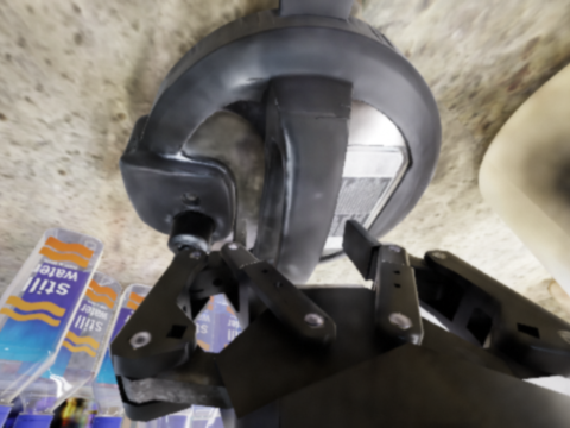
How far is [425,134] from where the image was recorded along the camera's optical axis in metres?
0.16

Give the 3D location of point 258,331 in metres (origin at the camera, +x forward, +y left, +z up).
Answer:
(0.078, 0.009, -0.037)

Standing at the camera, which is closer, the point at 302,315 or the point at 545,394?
the point at 545,394

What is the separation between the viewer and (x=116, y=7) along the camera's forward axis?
0.420ft

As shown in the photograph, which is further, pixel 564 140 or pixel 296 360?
pixel 564 140

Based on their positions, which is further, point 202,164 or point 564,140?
point 564,140

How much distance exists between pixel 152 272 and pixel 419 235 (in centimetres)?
35.7

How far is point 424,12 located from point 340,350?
187 millimetres

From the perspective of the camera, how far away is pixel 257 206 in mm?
183

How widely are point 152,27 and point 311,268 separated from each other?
172 millimetres

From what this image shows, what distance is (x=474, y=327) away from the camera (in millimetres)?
113

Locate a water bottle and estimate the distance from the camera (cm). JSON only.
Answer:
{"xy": [6, 335], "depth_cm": 17.3}

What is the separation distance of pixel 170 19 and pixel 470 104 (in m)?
0.21

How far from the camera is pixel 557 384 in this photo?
84 mm

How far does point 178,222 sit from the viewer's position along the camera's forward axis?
0.17 m

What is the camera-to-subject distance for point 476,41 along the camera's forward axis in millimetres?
174

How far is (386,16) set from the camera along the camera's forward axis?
0.510ft

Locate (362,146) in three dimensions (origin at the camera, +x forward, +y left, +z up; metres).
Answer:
(0.161, -0.045, 0.041)
